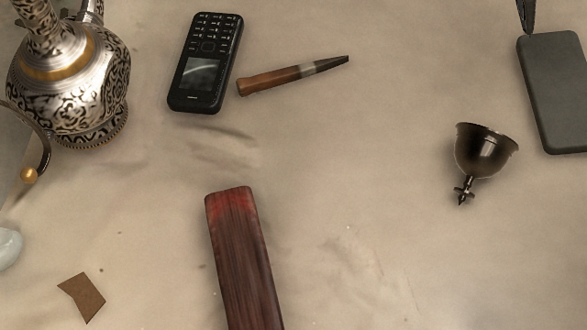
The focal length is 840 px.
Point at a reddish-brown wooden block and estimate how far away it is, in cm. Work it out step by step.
Pixel: (247, 300)
Edges: (216, 268), (268, 256)
Apparent span = √((268 - 216)² + (268 - 256)²) = 53 px
Actual span ≈ 4.0 cm
Distance = focal length · actual span / apparent span = 840 · 4.0 / 53 = 63.4 cm
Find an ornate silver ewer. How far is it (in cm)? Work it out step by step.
Pixel: (83, 74)
Edges: (5, 91), (126, 91)
Apparent span = 126 - 5 = 121 px
Actual span ≈ 9.6 cm
Distance = focal length · actual span / apparent span = 840 · 9.6 / 121 = 66.6 cm
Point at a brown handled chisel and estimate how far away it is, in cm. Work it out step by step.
Pixel: (279, 76)
Edges: (236, 88), (343, 63)
Apparent span = √((343 - 236)² + (88 - 63)²) = 110 px
Actual span ≈ 10.1 cm
Distance = focal length · actual span / apparent span = 840 · 10.1 / 110 = 77.1 cm
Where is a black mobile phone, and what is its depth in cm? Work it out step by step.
Pixel: (202, 46)
Edges: (180, 55), (231, 70)
Apparent span = √((231 - 180)² + (70 - 55)²) = 53 px
Actual span ≈ 5.0 cm
Distance = focal length · actual span / apparent span = 840 · 5.0 / 53 = 79.2 cm
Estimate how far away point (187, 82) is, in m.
0.75
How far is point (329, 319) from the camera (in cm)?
63.0
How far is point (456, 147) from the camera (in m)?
0.67
